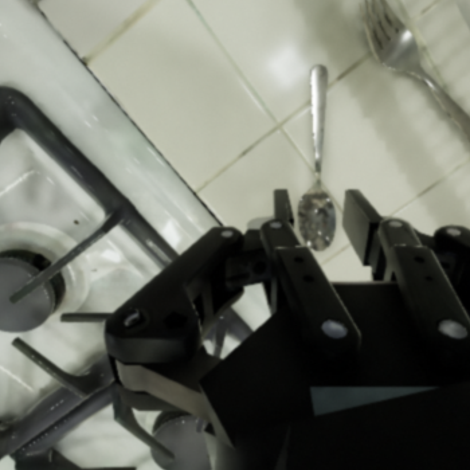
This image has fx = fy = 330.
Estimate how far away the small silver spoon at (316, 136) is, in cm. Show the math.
Physical size ≈ 13.4 cm
Edges: (316, 64), (316, 251)
Apparent size = 251 − 64 = 187 px
Depth = focal length × physical size / apparent size = 330 × 13.4 / 187 = 23.6 cm
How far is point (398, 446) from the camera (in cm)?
3.8
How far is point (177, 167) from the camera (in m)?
0.245
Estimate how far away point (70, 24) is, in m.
0.214
